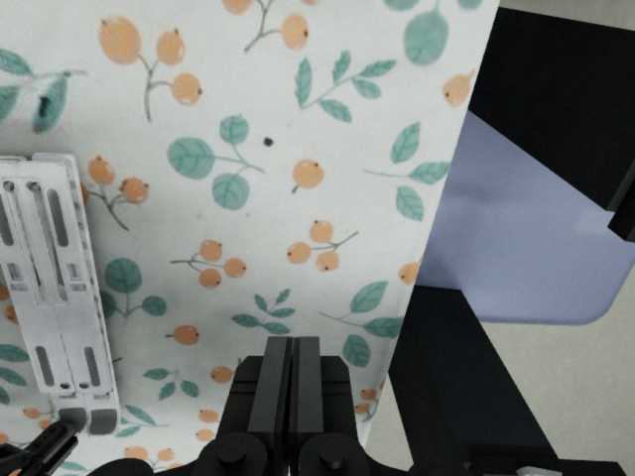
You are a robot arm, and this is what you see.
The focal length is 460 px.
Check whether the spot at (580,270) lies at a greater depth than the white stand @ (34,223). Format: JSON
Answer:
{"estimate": true}
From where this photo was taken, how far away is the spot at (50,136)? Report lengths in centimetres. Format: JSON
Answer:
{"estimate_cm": 33.0}
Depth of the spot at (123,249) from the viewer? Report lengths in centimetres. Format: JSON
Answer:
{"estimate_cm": 38.2}
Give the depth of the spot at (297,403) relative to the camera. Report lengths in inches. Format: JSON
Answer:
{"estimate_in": 3.7}
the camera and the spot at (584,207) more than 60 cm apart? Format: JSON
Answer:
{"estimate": true}
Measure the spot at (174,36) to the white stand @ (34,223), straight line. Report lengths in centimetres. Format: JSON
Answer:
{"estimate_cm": 16.7}
